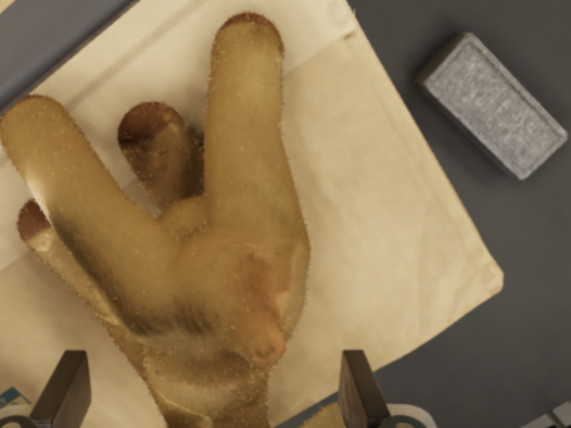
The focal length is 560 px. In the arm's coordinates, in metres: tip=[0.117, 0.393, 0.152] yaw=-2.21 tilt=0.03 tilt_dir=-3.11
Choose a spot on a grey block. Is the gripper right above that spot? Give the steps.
Grey block: at (489, 99)
Spot straight below the gripper: (214, 285)
Offset right in the image: about 0.219 m
Offset up in the image: about 0.049 m
Image right, in the arm's axes = (cos(yaw), sin(yaw)) = (cos(-2.21), sin(-2.21)) = (-0.597, -0.803)
Image up, in the arm's axes = (-sin(yaw), cos(yaw)) = (0.803, -0.597)
Move = offset right * image right + offset up * image up = 0.219 * (-0.597, -0.803) + 0.049 * (0.803, -0.597) = (-0.091, -0.205) m
New position = tip + move = (0.117, 0.393) + (-0.091, -0.205) = (0.026, 0.188) m
Distance to move = sqrt((-0.091)^2 + (-0.205)^2) = 0.224 m
Lined up (within 0.02 m)? 0.224 >= 0.02, so no
